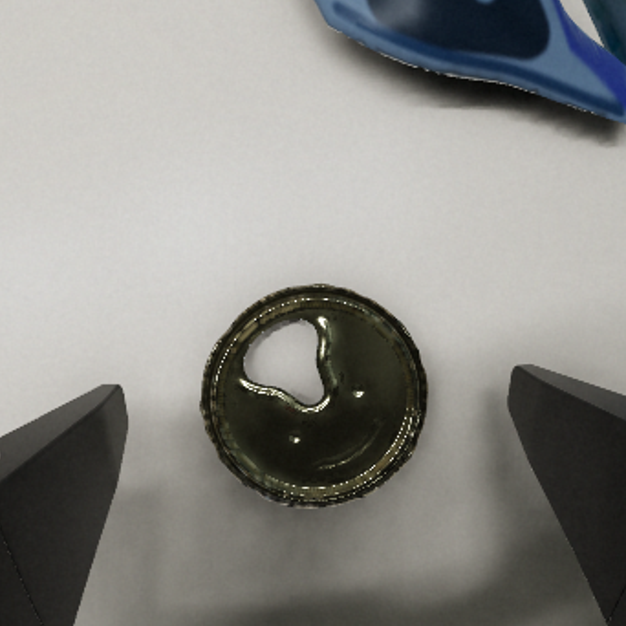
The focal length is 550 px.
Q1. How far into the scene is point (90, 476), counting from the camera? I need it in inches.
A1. The distance between the lens and point (90, 476) is 3.5 inches.

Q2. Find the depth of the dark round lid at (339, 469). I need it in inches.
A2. The estimated depth of the dark round lid at (339, 469) from the camera is 5.0 inches.

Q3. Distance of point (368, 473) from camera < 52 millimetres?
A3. no

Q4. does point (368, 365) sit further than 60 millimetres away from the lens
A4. yes

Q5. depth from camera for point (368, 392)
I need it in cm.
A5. Point (368, 392) lies at roughly 12.9 centimetres from the camera.

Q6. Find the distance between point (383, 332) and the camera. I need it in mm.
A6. Measured from the camera, point (383, 332) is 129 millimetres away.

